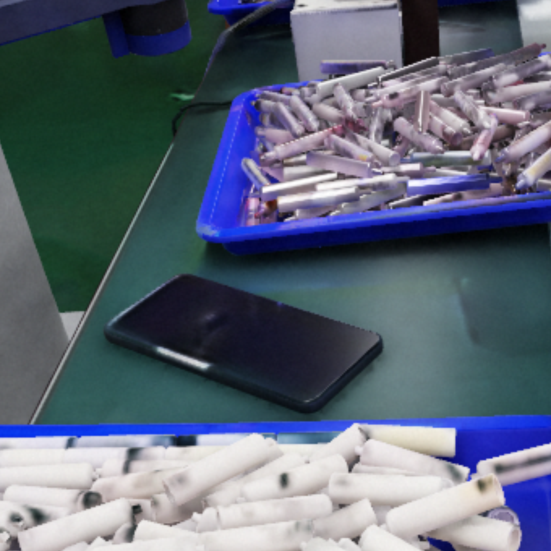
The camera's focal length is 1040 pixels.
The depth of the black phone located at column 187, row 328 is 0.652 meters.
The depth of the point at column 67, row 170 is 2.855 meters.
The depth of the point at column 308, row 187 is 0.742 meters.
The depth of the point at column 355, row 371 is 0.595 meters.
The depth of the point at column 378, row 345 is 0.609 meters.
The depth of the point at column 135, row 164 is 2.838 meters.
